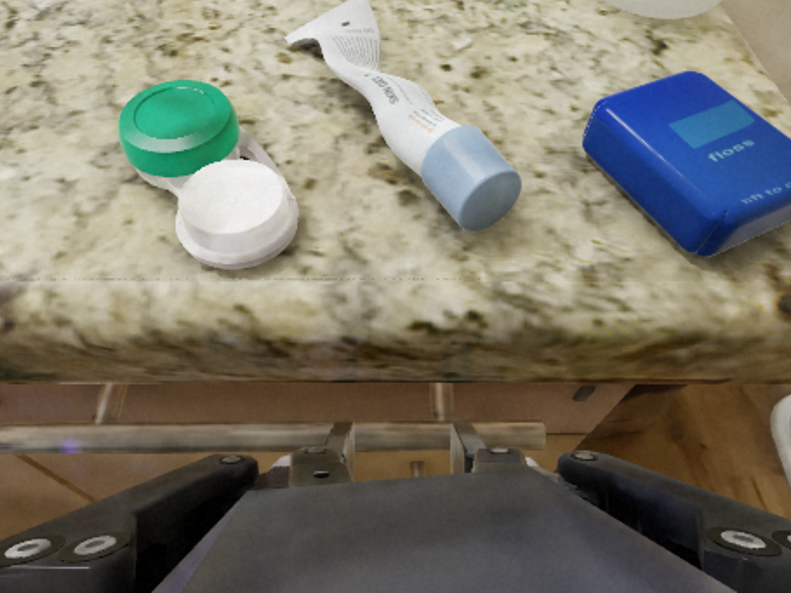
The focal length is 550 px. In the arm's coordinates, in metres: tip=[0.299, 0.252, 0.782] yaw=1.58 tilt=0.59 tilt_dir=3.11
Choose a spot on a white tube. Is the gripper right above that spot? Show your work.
White tube: pixel (348, 21)
Going straight down, the gripper lands: below the image
Gap right in the image ≈ -0.021 m
Gap up in the image ≈ 0.135 m
Image right, in the arm's axes = (cos(yaw), sin(yaw)) = (cos(1.58), sin(1.58)) = (-0.009, 1.000)
Image up, in the arm's axes = (-sin(yaw), cos(yaw)) = (-1.000, -0.009)
Move = gap right × image right + gap up × image up = -0.021 × (-0.009, 1.000) + 0.135 × (-1.000, -0.009) = (-0.135, -0.022) m
Goal = tip + move = (0.299, 0.252) + (-0.135, -0.022) = (0.164, 0.230) m
Length of the move = √((-0.135)² + (-0.022)²) = 0.137 m
Lined up (within 0.02 m)? 0.137 ≥ 0.02, so no
